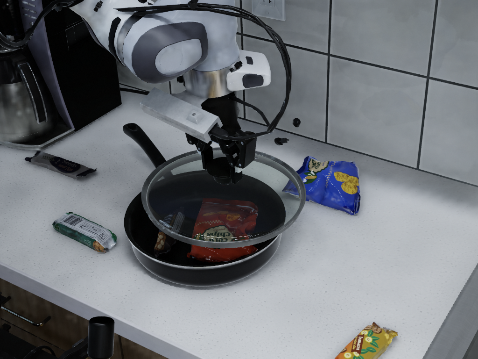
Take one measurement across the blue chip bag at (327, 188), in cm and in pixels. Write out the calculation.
True span ≈ 8.6 cm
Edge pixels: (326, 206), (331, 161)
Apparent span = sqrt((331 - 326)^2 + (206 - 161)^2) = 45 px
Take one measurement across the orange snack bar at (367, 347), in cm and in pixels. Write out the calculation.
True span ≈ 4.3 cm
Edge pixels: (356, 336), (378, 357)
Apparent span = sqrt((378 - 356)^2 + (357 - 336)^2) = 30 px
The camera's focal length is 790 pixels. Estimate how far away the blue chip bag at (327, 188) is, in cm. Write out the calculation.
Depth = focal length * true span / apparent span = 790 * 8.6 / 45 = 151.0 cm
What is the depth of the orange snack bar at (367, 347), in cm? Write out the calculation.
Depth = focal length * true span / apparent span = 790 * 4.3 / 30 = 113.2 cm
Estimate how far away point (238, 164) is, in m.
1.24
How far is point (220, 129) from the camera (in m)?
1.10
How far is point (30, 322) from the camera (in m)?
1.40
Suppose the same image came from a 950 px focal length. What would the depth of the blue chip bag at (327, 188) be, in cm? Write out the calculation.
Depth = focal length * true span / apparent span = 950 * 8.6 / 45 = 181.6 cm
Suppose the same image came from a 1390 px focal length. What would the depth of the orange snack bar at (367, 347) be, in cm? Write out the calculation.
Depth = focal length * true span / apparent span = 1390 * 4.3 / 30 = 199.2 cm
